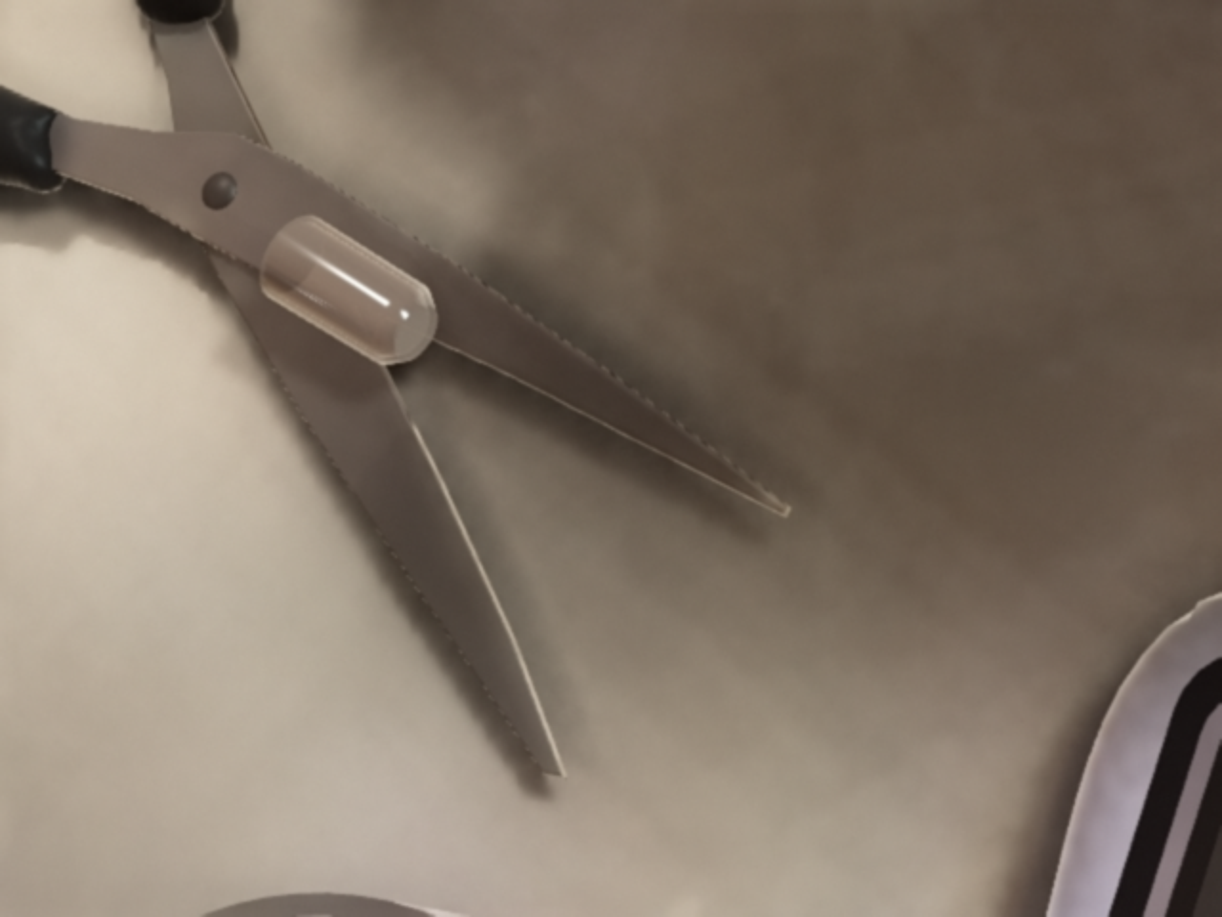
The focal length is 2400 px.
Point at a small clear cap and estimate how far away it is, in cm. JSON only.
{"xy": [352, 298], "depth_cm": 28.8}
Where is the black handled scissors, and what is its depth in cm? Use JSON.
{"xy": [222, 195], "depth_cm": 31.2}
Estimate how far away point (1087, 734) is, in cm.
26.0
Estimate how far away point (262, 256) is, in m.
0.309
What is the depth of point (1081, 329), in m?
0.272
